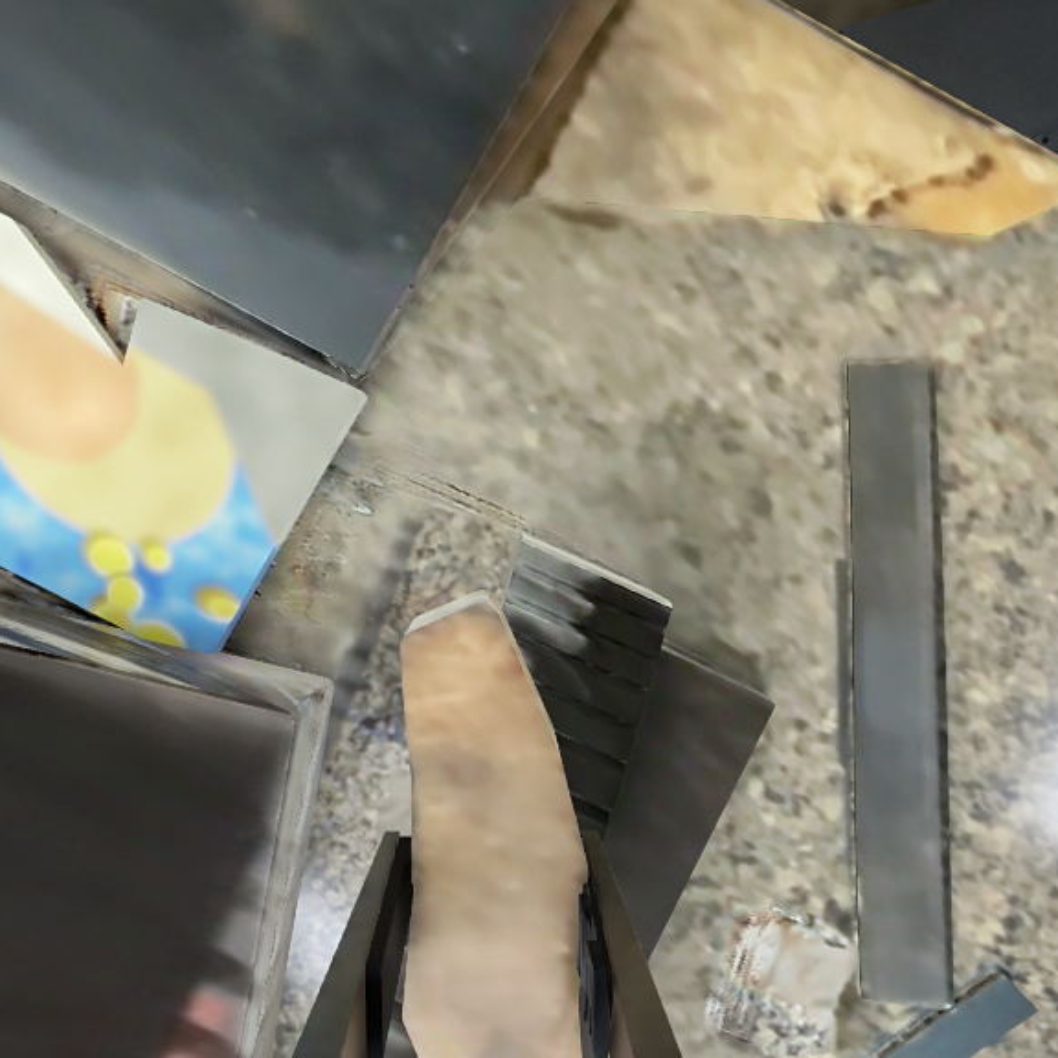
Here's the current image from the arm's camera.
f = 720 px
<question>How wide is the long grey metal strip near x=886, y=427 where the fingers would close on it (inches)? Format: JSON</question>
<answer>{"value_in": 1.5}</answer>
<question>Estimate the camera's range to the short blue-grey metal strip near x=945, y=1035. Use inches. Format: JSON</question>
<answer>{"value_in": 11.6}</answer>
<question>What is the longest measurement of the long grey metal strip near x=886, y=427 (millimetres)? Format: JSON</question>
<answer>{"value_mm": 262}</answer>
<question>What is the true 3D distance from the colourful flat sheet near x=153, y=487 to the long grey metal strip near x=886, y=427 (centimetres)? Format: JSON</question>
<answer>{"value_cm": 29.6}</answer>
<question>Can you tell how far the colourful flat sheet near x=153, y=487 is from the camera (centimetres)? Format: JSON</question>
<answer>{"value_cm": 29.0}</answer>
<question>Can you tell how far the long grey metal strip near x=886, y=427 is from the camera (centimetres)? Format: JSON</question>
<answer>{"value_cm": 29.1}</answer>
